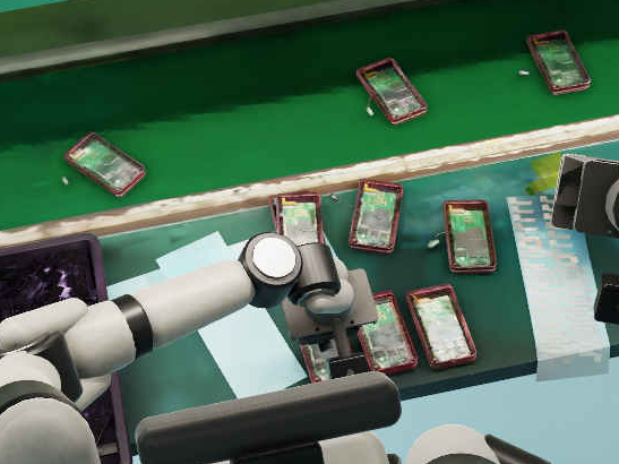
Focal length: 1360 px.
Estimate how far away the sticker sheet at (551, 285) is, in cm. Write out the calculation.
Real size ≈ 8.8 cm
Opposite edges: (525, 290), (593, 279)
Size in pixels = √((593 - 525)² + (290 - 279)²) = 69 px
Depth = focal length × real size / size in pixels = 1360 × 8.8 / 69 = 173.4 cm
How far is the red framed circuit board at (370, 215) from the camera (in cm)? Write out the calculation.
Real size ≈ 5.7 cm
Opposite edges: (354, 213), (398, 219)
Size in pixels = √((398 - 354)² + (219 - 213)²) = 44 px
Depth = focal length × real size / size in pixels = 1360 × 5.7 / 44 = 176.2 cm
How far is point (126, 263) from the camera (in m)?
1.76
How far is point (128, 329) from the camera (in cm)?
131.5
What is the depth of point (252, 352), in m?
1.67
